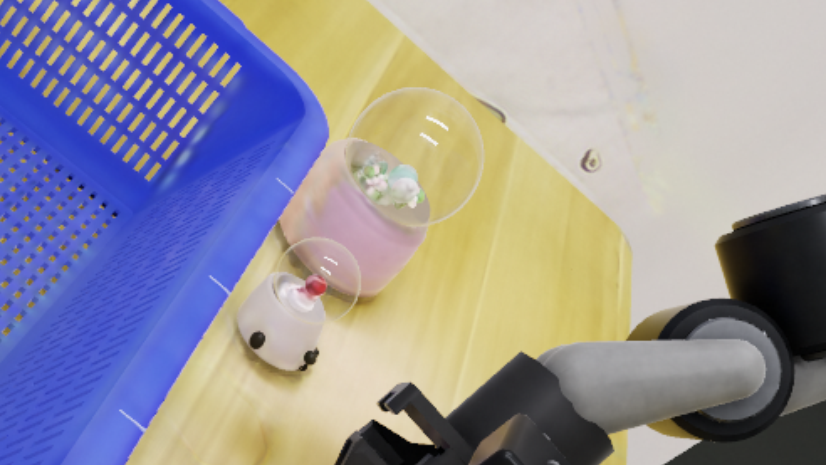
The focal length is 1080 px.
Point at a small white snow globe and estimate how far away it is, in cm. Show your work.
Position in the image: (276, 313)
Edge pixels: (262, 358), (338, 243)
Span in pixels = √((338 - 262)² + (358 - 243)²) = 138 px
Physical span ≈ 6.9 cm
Distance from the camera = focal length × physical span / span in pixels = 1080 × 6.9 / 138 = 54.0 cm
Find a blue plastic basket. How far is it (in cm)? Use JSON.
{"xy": [172, 249], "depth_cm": 43.3}
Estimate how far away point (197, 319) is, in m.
0.372
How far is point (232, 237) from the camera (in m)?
0.413
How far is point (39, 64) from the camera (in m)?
0.521
